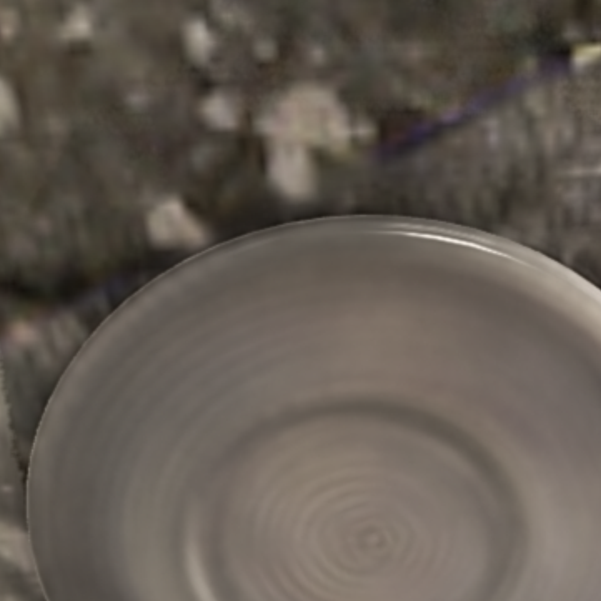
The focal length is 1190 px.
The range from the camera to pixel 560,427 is 0.123 m.
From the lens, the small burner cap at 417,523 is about 0.130 m away.
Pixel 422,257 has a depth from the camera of 0.116 m.
